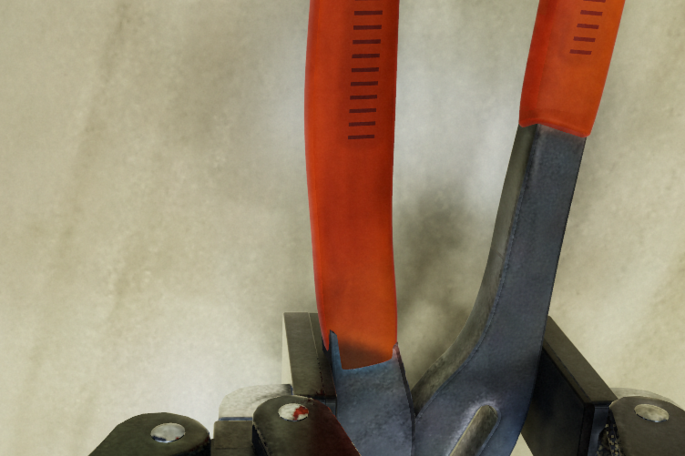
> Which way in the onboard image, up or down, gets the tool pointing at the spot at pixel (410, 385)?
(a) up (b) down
(b)
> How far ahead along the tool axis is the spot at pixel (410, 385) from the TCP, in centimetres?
1.2 centimetres.
